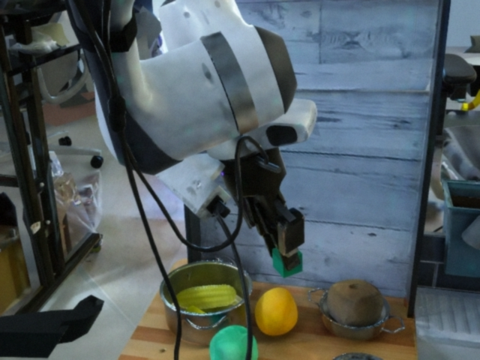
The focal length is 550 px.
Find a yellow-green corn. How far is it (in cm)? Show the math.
Pixel: (196, 297)
Edge pixels: (205, 285), (207, 308)
Span in pixels = sqrt((207 - 205)^2 + (308 - 285)^2) = 23 px
True span ≈ 3.4 cm
Distance from the camera = focal length * true span / span in pixels = 550 * 3.4 / 23 = 81.3 cm
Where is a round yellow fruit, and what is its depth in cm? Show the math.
Pixel: (280, 311)
Edge pixels: (265, 292), (285, 332)
Span in pixels = sqrt((285 - 265)^2 + (332 - 292)^2) = 45 px
True span ≈ 6.2 cm
Distance from the camera = focal length * true span / span in pixels = 550 * 6.2 / 45 = 75.8 cm
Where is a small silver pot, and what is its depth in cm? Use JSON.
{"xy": [348, 330], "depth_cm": 76.4}
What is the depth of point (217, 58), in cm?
46.7
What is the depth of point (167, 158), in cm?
48.4
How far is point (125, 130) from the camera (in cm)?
45.4
